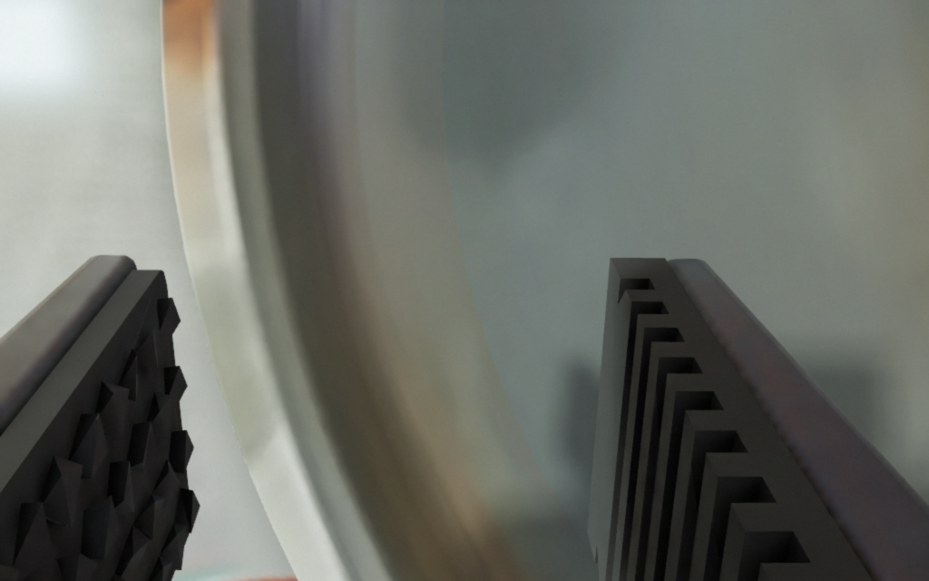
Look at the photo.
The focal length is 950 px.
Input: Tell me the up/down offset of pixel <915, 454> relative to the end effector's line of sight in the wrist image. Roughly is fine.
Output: Target offset 4 inches down.
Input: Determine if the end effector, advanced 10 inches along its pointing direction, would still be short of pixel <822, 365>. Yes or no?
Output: no
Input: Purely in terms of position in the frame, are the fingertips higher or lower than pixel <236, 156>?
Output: The fingertips are lower in the frame.
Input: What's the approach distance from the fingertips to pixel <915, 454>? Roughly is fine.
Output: Approximately 5 inches.
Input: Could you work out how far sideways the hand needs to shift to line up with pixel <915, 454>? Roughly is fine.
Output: For pixel <915, 454>: 5 inches to the right.
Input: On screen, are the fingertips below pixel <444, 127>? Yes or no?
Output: Yes.
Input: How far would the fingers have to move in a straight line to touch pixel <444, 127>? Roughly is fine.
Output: Looks like 6 inches.
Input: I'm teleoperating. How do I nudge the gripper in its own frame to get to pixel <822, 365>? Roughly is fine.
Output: Move 4 inches to the right, 3 inches down and 5 inches forward.
